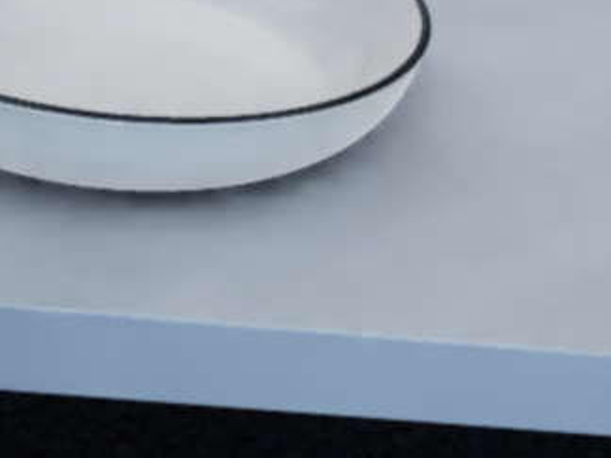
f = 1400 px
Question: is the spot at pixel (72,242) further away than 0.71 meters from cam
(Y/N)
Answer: N

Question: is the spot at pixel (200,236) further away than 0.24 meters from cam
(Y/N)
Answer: Y

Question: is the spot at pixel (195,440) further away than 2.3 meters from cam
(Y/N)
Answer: N

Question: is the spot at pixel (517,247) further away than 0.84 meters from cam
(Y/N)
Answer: N

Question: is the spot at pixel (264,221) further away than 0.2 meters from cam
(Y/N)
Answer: Y

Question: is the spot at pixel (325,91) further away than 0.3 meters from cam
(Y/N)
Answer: Y

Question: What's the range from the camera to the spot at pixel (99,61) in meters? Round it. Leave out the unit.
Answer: 0.41

